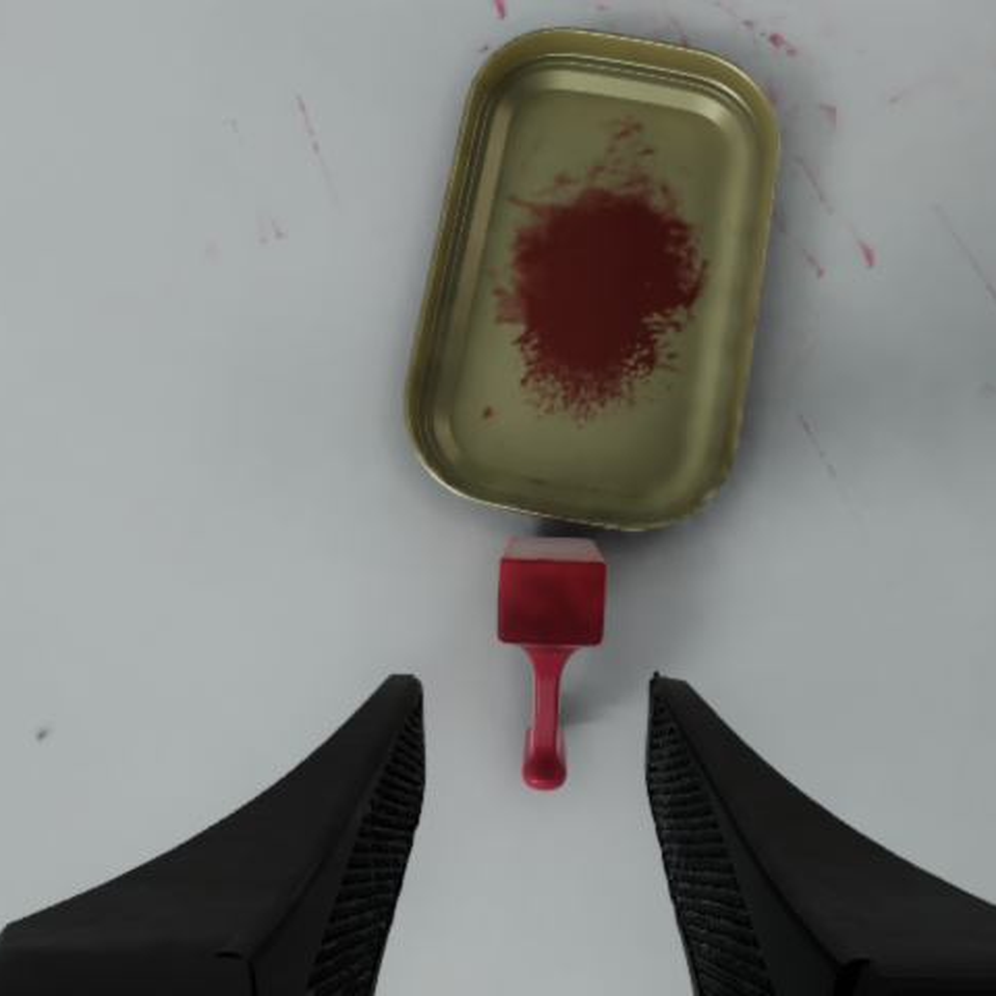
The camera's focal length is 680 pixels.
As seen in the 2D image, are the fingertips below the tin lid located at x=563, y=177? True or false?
True
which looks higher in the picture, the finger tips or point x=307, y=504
Point x=307, y=504
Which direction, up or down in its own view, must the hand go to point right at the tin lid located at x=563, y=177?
Up
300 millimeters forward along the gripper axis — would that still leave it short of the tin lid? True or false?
False
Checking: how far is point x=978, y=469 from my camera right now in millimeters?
183 millimeters
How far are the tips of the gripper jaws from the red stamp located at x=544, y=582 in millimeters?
27 millimeters
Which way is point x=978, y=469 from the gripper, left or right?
Right
